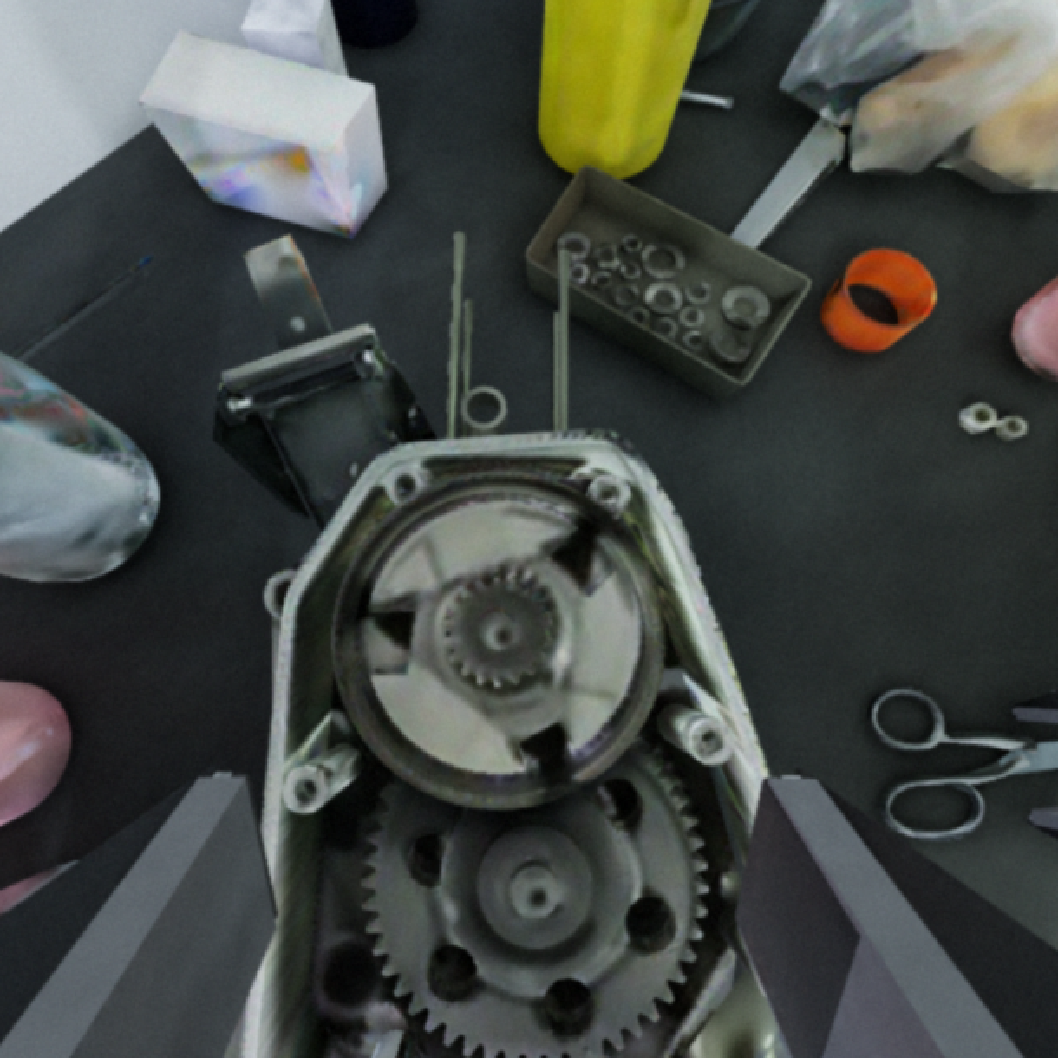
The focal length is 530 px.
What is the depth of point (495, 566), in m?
0.140
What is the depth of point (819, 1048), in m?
0.056
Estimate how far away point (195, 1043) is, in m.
0.057
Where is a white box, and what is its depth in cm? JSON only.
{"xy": [295, 117], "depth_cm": 27.6}
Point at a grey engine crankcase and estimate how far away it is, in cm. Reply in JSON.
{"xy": [436, 816], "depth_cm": 14.6}
